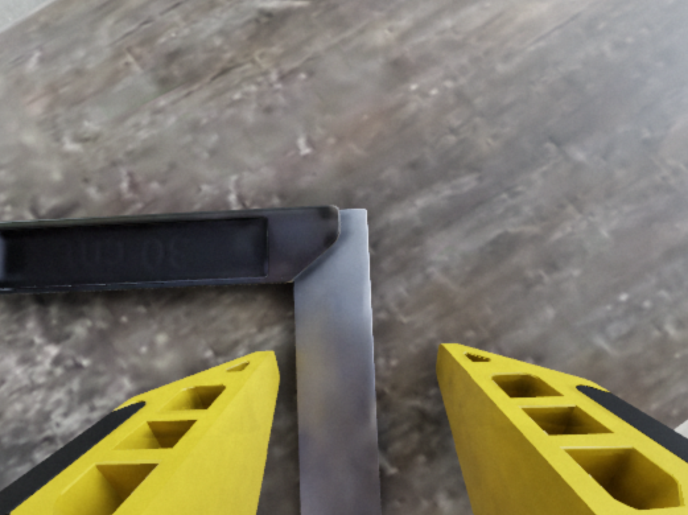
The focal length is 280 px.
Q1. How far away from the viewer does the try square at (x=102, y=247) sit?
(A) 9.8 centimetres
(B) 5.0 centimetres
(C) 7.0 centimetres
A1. (A)

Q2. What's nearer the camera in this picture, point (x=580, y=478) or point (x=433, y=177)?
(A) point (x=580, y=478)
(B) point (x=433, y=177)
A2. (A)

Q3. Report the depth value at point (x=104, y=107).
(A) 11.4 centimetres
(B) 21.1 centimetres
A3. (A)

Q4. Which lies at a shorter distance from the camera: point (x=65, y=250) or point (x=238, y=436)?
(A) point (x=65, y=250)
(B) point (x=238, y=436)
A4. (B)

